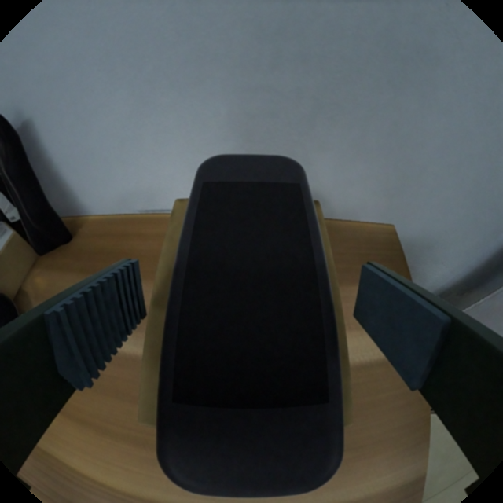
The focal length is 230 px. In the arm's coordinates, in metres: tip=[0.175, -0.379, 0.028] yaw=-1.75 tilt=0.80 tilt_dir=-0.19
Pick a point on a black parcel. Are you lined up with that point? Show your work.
Black parcel: at (29, 192)
Where the gripper would land if it went straight down: (248, 299)
Gap right in the image ≈ -0.294 m
Gap up in the image ≈ 0.137 m
Image right, in the arm's axes = (cos(yaw), sin(yaw)) = (cos(-1.75), sin(-1.75)) = (-0.178, -0.984)
Image up, in the arm's axes = (-sin(yaw), cos(yaw)) = (0.984, -0.178)
Move = gap right · image right + gap up · image up = -0.294 · (-0.178, -0.984) + 0.137 · (0.984, -0.178) = (0.187, 0.265) m
Target = tip + move = (0.175, -0.379) + (0.187, 0.265) = (0.362, -0.114) m
Distance to move = √(0.187² + 0.265²) = 0.324 m
Lined up (within 0.02 m)? 0.324 ≥ 0.02, so no
